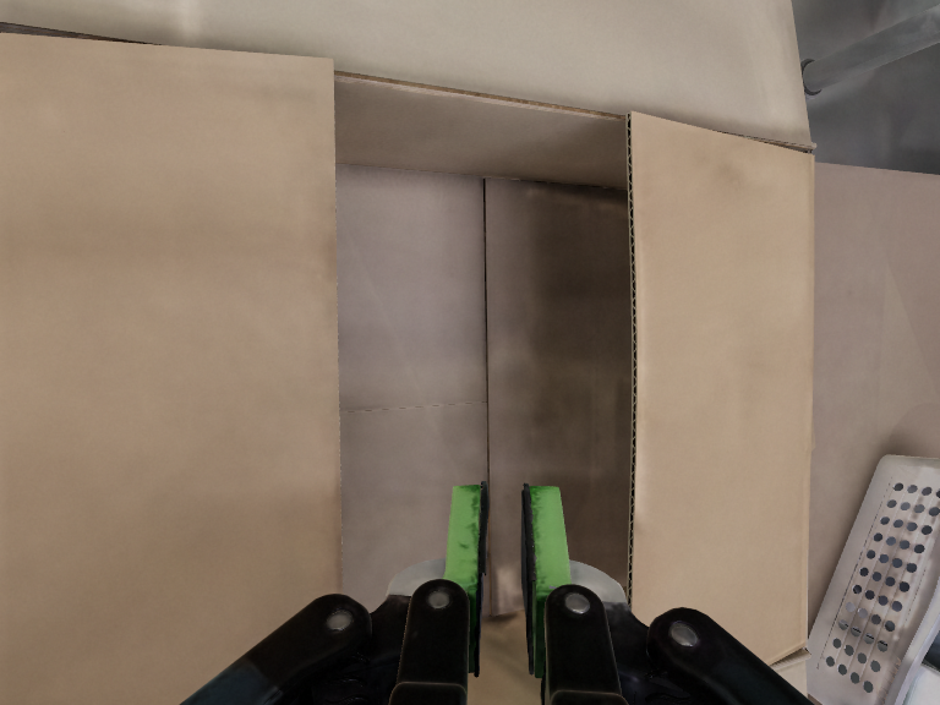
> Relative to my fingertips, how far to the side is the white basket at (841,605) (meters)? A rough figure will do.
Right 0.25 meters
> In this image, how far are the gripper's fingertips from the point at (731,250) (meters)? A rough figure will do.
~0.15 meters
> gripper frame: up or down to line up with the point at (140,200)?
Up
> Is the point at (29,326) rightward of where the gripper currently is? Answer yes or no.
No
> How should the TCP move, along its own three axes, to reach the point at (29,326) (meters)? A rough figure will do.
Left 0.12 meters, up 0.05 meters, forward 0.01 meters
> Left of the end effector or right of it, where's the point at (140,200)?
Left
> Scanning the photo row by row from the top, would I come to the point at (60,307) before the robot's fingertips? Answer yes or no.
Yes
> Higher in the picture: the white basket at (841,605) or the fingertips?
The fingertips
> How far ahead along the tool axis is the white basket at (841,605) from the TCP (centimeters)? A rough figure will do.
~20 centimeters
